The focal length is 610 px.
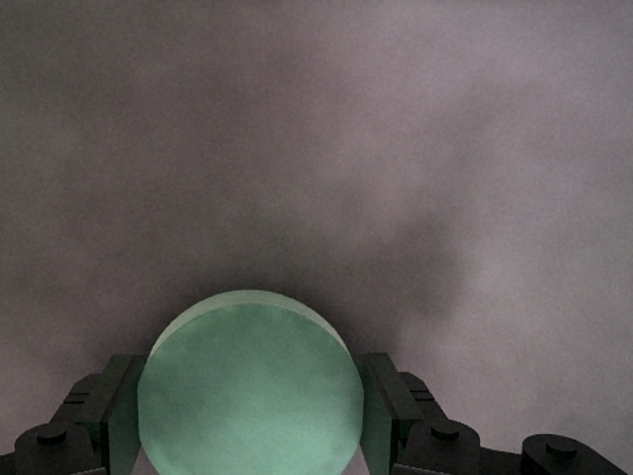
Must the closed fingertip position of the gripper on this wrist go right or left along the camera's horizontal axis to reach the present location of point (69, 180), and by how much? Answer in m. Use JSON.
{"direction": "left", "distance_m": 0.044}

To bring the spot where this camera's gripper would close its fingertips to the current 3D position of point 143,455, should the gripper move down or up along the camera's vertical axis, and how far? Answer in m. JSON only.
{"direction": "down", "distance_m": 0.020}

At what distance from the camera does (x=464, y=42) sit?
0.486 feet

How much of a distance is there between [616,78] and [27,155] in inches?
5.68

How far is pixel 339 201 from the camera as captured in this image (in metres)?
0.153

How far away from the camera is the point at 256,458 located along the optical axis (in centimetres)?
14.5

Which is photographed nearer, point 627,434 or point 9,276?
point 9,276

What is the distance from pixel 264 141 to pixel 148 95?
0.097 ft

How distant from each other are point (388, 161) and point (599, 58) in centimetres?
5.6

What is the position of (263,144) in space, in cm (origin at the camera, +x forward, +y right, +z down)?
(14.8, -1.3, -2.3)

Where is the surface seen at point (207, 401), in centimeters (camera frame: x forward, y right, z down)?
(14.2, -2.6, 3.9)

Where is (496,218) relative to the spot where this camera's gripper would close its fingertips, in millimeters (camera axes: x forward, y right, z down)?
(9, 62, -44)

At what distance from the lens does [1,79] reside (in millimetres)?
138

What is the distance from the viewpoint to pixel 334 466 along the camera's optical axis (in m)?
0.148

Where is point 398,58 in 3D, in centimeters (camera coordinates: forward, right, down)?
(14.7, 2.0, -4.3)

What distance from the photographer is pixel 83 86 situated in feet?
0.461

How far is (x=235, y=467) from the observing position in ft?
0.477

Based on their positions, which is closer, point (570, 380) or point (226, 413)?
point (226, 413)

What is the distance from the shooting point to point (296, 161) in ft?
0.490

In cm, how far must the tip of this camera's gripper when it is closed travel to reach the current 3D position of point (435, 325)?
5.1

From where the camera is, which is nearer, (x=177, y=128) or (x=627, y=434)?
(x=177, y=128)

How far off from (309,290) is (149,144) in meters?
0.054

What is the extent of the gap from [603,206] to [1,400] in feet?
0.533

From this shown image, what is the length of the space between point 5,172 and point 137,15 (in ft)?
0.161

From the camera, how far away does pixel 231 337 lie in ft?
0.455
